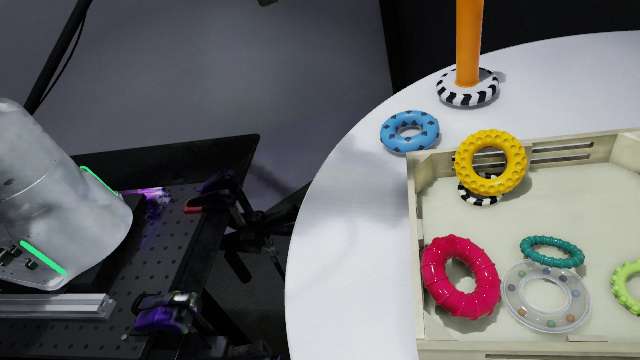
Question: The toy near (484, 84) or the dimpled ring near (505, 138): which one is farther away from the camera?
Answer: The toy

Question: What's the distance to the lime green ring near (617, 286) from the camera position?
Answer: 405mm

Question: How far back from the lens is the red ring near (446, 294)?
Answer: 405mm

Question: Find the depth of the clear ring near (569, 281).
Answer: 413mm

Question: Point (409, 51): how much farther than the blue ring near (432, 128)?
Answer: 1469mm

